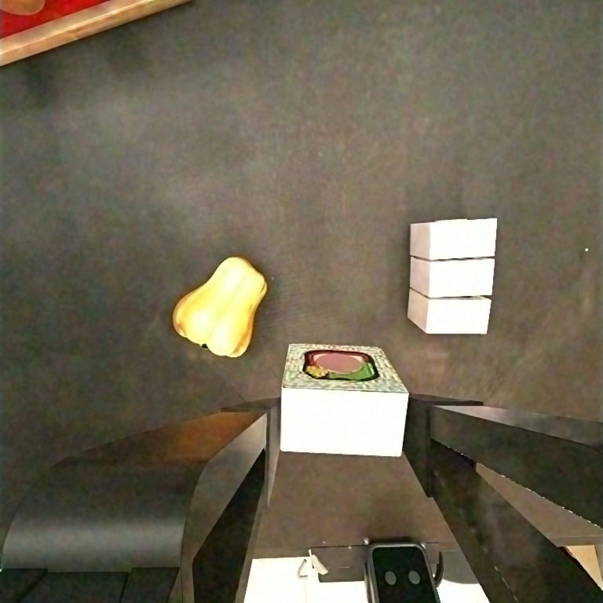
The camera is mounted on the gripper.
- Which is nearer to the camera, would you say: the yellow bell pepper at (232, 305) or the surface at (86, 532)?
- the surface at (86, 532)
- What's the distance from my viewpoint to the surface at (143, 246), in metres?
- roughly 0.218 m
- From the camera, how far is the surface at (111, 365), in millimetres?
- roughly 238 mm
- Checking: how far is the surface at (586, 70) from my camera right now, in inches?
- roughly 7.4 in
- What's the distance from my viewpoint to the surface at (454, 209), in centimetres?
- roughly 20.8 cm
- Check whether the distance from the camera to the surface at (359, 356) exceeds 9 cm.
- yes
